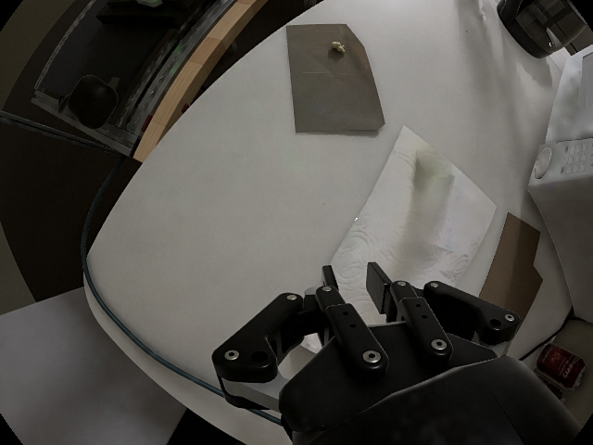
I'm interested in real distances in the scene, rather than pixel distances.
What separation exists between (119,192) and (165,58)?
1004 millimetres

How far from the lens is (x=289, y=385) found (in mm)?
65

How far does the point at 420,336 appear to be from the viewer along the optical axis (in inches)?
2.88

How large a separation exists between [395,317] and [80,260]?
5.220 feet

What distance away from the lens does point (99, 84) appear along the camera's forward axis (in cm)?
19.0

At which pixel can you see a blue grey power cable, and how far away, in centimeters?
(148, 350), 25.3 centimeters

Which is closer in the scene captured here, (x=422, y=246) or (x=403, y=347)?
(x=403, y=347)

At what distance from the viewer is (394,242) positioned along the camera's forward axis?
0.835ft

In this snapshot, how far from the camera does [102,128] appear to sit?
0.269 metres

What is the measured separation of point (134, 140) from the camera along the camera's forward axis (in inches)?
10.29

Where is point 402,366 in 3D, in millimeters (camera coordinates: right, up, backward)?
(36, -48, -66)

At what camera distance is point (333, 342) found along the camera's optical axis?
0.085 meters

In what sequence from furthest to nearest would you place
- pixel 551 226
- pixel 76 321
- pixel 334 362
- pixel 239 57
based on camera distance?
pixel 239 57 → pixel 76 321 → pixel 551 226 → pixel 334 362

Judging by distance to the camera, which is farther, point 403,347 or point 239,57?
point 239,57

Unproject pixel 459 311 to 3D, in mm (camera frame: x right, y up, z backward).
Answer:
(81, -45, -97)

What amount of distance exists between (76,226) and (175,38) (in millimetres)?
1347

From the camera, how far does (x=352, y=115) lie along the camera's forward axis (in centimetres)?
25.3

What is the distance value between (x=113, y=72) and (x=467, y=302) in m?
0.479
